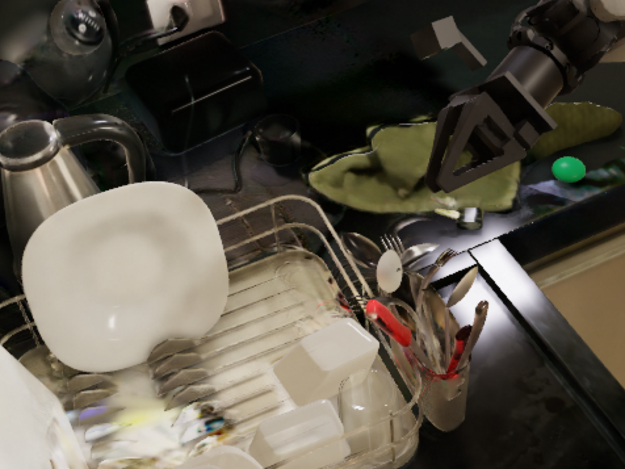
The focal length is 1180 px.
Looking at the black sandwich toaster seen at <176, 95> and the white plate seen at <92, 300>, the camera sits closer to the white plate.
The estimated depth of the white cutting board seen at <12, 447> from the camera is 1.10 m.
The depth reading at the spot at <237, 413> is 1.33 m.
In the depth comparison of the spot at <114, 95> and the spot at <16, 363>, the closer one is the spot at <16, 363>.
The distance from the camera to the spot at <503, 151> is 1.03 m.
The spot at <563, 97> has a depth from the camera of 1.69 m.
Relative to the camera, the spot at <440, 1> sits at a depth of 1.90 m.
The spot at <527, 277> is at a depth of 1.45 m.
